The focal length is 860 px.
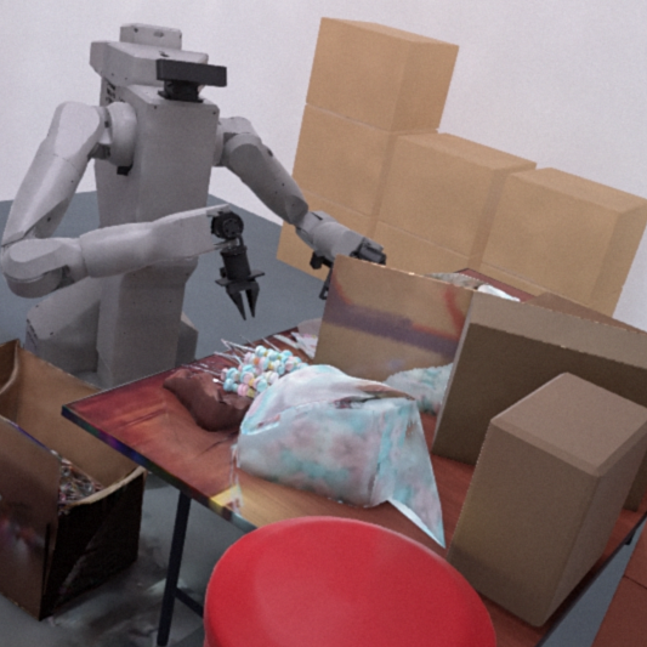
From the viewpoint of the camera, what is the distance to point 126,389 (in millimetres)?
1733

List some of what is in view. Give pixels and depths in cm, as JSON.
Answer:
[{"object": "brown cloth", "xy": [213, 418], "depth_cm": 164.1}]

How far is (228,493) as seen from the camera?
1480 mm

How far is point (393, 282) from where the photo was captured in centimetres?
181.8

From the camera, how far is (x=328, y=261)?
85.51 inches

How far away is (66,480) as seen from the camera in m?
2.047

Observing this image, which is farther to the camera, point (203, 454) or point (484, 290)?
point (484, 290)

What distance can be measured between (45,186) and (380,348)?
2.712 feet

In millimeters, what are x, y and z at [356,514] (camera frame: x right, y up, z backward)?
(58, -335, -1499)

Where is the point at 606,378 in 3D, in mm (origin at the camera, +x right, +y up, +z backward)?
(529, -102, -1602)

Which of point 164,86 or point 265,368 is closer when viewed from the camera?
point 265,368

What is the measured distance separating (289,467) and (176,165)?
91.9 centimetres

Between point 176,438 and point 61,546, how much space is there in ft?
1.673

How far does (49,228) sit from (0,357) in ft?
1.290

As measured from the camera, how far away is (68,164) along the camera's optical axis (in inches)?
77.59

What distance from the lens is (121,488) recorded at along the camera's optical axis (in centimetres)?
200.7

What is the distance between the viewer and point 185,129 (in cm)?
207.7

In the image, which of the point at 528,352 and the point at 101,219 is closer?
the point at 528,352
